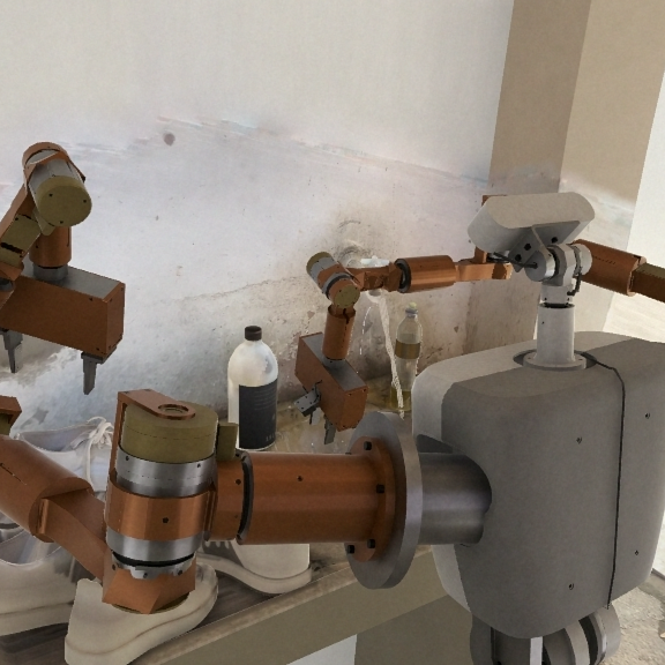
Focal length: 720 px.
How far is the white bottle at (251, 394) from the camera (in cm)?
132.2
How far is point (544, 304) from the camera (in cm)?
79.6
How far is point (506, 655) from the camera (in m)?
0.826
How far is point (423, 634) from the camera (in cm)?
171.7
